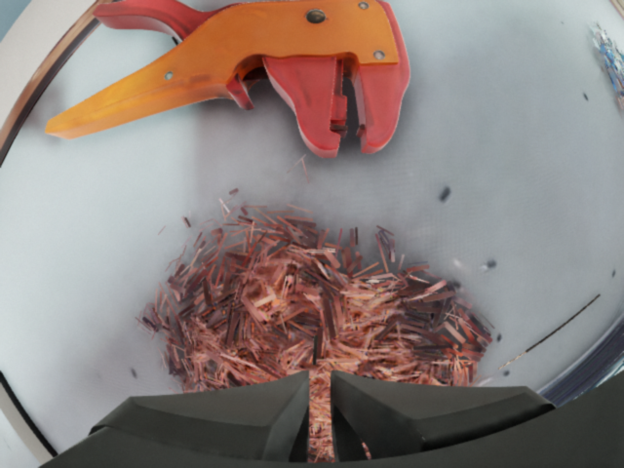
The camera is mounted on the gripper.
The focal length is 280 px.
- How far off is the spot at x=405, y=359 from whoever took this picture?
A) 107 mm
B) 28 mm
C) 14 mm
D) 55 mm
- A)
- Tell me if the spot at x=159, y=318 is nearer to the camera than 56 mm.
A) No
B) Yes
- A)
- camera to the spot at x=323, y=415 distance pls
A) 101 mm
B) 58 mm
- A)
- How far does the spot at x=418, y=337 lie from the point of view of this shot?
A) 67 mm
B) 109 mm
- B)
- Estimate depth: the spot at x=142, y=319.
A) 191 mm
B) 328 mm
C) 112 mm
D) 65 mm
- C)
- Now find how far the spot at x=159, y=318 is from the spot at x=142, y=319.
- 9 mm
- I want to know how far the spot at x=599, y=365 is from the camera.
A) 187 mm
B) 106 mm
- B)
